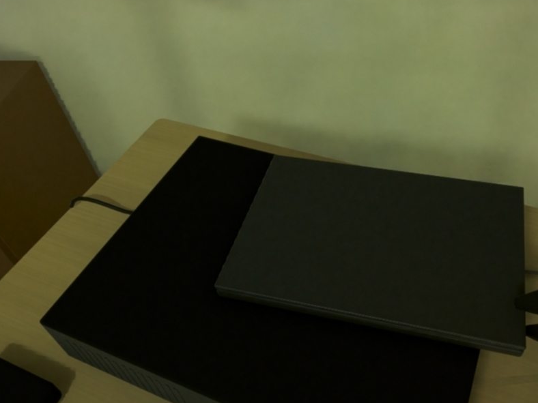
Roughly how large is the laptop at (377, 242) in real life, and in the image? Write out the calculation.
Real size ~ 33.8 cm
Edge pixels: (246, 216), (524, 272)
Apparent size = sqrt((524 - 246)**2 + (272 - 216)**2) = 284 px
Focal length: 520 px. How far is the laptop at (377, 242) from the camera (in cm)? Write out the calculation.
Depth = focal length * real size / apparent size = 520 * 33.8 / 284 = 61.9 cm
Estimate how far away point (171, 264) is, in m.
0.651
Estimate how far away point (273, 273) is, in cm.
60.4
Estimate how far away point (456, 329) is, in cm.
53.8
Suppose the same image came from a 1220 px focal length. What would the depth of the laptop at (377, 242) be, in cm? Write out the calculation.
Depth = focal length * real size / apparent size = 1220 * 33.8 / 284 = 145.2 cm
